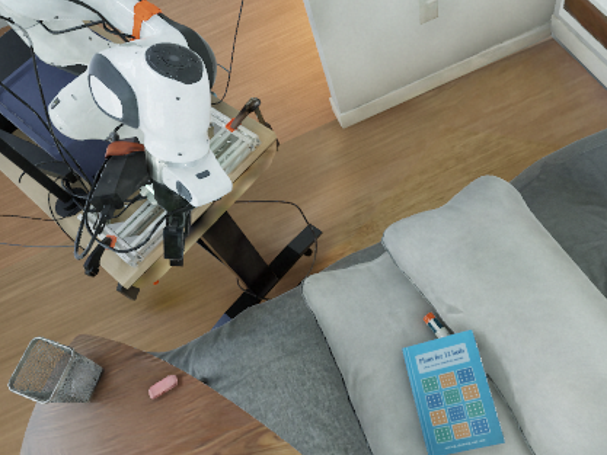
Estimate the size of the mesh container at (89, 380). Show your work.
Real span ≈ 13.8 cm
Opposite edges: (20, 359), (92, 395)
Span in the image = √((92 − 20)² + (395 − 359)²) = 80 px
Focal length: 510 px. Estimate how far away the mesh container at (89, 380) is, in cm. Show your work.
Distance from the camera = focal length × real span / span in the image = 510 × 13.8 / 80 = 88.0 cm
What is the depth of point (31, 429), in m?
0.942
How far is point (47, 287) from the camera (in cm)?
234.5
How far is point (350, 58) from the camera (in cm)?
214.8
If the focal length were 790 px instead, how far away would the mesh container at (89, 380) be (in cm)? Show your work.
Distance from the camera = focal length × real span / span in the image = 790 × 13.8 / 80 = 136.3 cm
